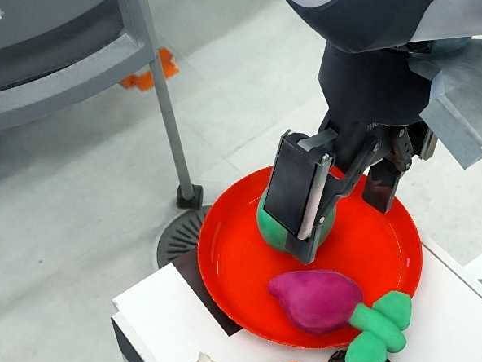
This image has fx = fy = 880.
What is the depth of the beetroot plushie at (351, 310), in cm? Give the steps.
Actual size ≈ 9.1 cm
Edges: (306, 270), (399, 352)
Size in pixels = sqrt((399 - 306)^2 + (352 - 270)^2) = 124 px
Depth = focal length * actual size / size in pixels = 880 * 9.1 / 124 = 64.6 cm
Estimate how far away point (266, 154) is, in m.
1.901
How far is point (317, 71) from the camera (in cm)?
206.6
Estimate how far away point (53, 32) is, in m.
1.498
